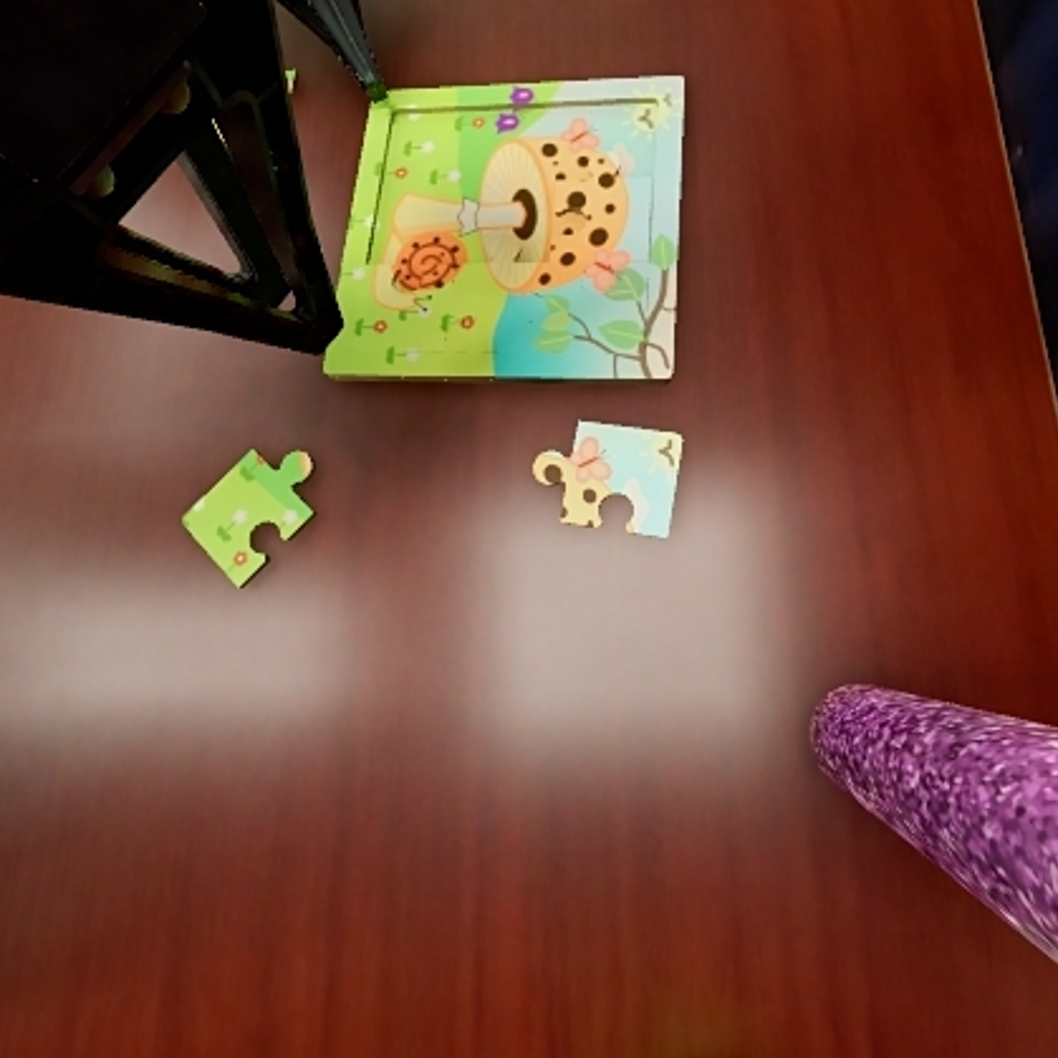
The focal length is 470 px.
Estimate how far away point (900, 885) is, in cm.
15.0
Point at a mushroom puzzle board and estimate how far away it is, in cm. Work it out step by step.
Position in the image: (443, 140)
Endpoints: (349, 225), (679, 231)
Size in pixels = sqrt((679 - 349)^2 + (231 - 225)^2) = 330 px
Real size: about 14.4 cm
Depth = focal length * real size / size in pixels = 470 * 14.4 / 330 = 20.5 cm
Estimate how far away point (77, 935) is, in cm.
17.0
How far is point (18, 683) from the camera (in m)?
0.19
